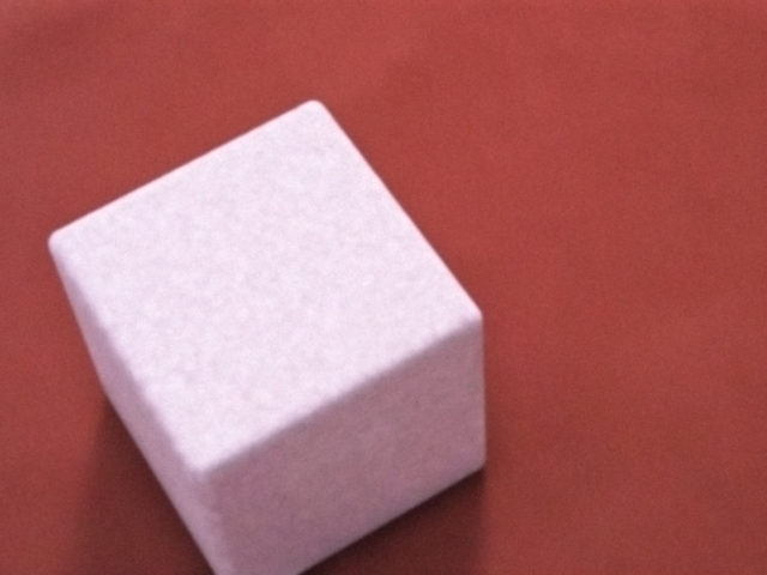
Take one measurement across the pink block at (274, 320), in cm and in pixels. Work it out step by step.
Actual span ≈ 8.0 cm
Edge pixels: (184, 166), (390, 519)
Span in pixels = sqrt((390 - 184)^2 + (519 - 166)^2) = 409 px
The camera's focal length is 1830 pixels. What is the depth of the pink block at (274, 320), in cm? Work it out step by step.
Depth = focal length * actual span / span in pixels = 1830 * 8.0 / 409 = 35.8 cm
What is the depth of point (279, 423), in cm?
31.0
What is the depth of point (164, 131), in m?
0.42
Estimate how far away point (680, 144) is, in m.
0.41
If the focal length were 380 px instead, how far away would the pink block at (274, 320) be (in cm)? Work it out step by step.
Depth = focal length * actual span / span in pixels = 380 * 8.0 / 409 = 7.4 cm
